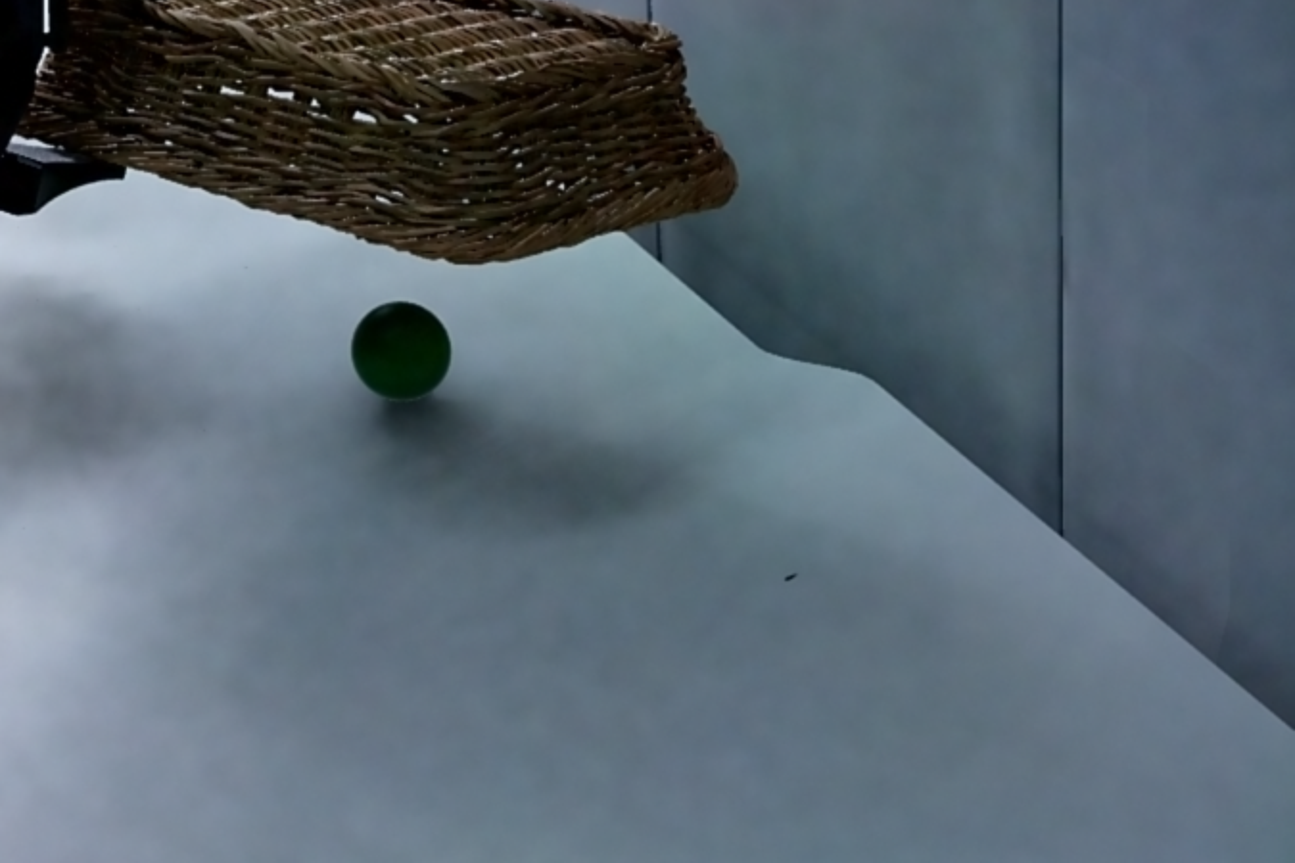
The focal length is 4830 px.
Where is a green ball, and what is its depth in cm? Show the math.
Position in the image: (388, 334)
Edge pixels: (351, 350), (450, 350)
Span in the image = 450 - 351 = 99 px
Actual span: about 4.4 cm
Depth = focal length * actual span / span in the image = 4830 * 4.4 / 99 = 214.7 cm
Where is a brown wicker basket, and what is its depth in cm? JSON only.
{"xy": [505, 69], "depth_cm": 199.2}
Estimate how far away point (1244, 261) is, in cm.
186.2
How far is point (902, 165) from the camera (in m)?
2.12
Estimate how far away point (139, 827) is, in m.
1.82
